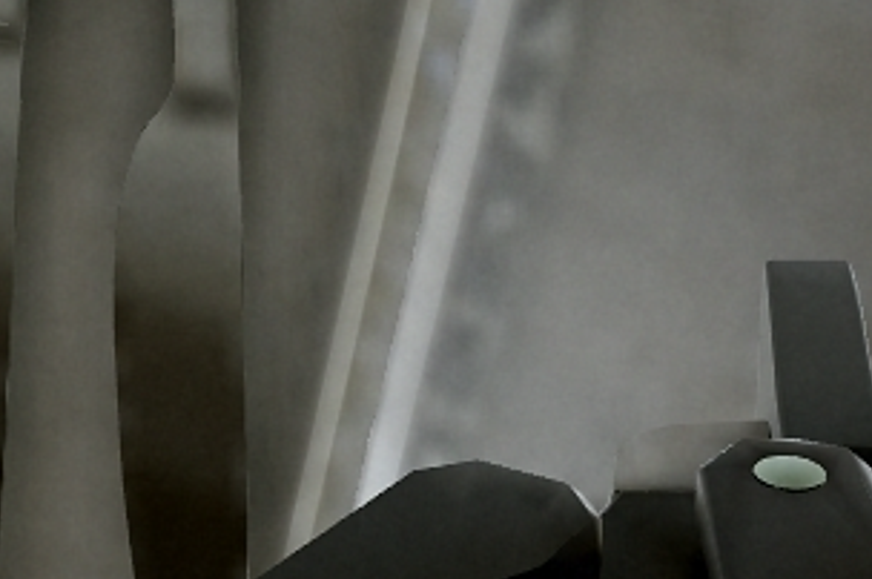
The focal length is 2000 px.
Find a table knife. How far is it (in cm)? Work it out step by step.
Pixel: (167, 210)
Edge pixels: (115, 264), (243, 262)
Size in the image = sqrt((243 - 115)^2 + (264 - 262)^2) = 128 px
Real size ≈ 2.0 cm
Depth = focal length * real size / size in the image = 2000 * 2.0 / 128 = 31.2 cm
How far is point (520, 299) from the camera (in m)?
0.308
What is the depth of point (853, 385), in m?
0.144
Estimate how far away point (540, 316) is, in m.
0.309
